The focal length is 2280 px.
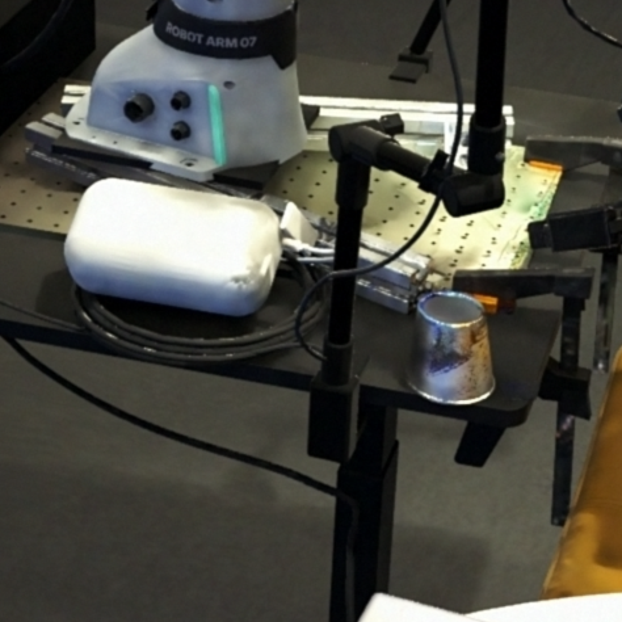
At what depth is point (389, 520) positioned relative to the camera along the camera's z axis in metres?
2.311

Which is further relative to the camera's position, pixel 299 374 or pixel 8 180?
pixel 8 180

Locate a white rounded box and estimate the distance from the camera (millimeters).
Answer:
(206, 268), 1862 millimeters

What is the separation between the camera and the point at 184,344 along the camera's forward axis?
1.855 meters

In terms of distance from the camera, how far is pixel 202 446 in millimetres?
2043

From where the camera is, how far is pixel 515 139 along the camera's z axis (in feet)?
7.383

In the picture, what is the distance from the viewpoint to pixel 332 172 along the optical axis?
84.91 inches

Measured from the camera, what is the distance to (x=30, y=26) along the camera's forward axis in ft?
7.261

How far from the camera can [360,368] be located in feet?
6.115

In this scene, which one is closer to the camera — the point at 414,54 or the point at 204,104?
the point at 204,104

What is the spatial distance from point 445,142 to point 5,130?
1.390 ft

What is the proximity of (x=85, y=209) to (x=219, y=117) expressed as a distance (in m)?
0.183

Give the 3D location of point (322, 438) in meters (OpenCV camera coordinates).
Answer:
(0.009, 0.105, 1.862)

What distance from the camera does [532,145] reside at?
2176 millimetres

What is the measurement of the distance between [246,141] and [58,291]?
224 mm

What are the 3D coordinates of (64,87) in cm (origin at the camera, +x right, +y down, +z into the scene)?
(-24.7, -22.4, 229.2)

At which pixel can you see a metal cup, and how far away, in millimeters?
(442, 352), 1822 millimeters

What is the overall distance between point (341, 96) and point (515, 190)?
0.262 m

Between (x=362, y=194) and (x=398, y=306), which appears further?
(x=398, y=306)
